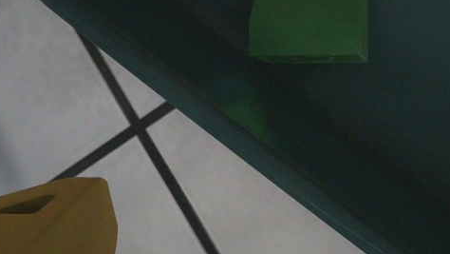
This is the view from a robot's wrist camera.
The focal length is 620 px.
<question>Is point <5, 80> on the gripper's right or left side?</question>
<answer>Left</answer>
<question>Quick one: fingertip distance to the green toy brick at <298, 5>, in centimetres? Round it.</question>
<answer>~9 centimetres</answer>
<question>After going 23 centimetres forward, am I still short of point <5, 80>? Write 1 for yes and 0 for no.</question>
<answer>0</answer>
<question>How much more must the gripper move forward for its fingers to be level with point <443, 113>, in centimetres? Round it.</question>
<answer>~9 centimetres</answer>
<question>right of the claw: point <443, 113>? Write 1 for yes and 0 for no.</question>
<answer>1</answer>
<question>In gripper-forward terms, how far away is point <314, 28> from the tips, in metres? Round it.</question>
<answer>~0.08 metres</answer>
